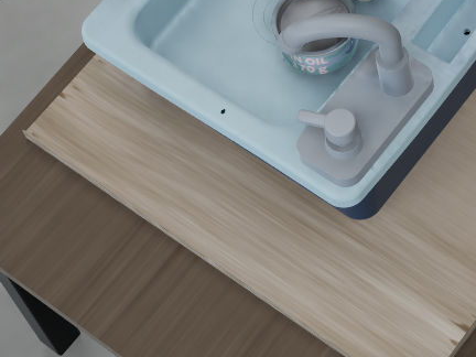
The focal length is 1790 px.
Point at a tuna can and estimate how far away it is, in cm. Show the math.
Pixel: (298, 62)
Opposite edges: (290, 64), (354, 52)
Span in the image = sqrt((354 - 290)^2 + (64 - 52)^2) = 65 px
Real span ≈ 5.1 cm
Distance from the camera = focal length * real span / span in the image = 1790 * 5.1 / 65 = 140.4 cm
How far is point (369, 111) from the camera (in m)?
1.28
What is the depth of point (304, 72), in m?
1.38
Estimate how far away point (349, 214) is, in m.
1.33
